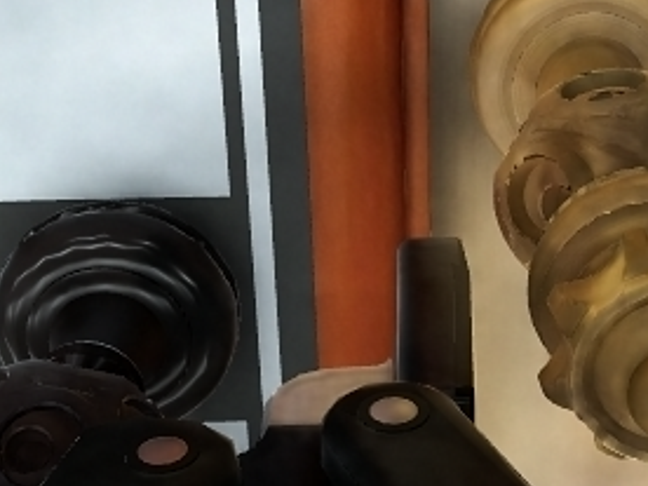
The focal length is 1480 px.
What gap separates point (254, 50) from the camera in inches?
8.54

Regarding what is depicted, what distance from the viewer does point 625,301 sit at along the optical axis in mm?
143

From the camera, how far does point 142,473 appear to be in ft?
0.371

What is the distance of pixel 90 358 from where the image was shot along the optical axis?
0.665 feet

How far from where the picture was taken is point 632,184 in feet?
0.518

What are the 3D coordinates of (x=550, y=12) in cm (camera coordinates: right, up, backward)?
(3.4, 3.5, -22.2)

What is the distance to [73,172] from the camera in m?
0.225

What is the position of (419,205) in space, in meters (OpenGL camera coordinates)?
(0.015, 0.006, -0.233)

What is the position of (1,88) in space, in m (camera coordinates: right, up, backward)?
(-0.047, 0.023, -0.221)

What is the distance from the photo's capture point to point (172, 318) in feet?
0.724

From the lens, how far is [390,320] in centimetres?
23.7

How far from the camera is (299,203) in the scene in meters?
0.226
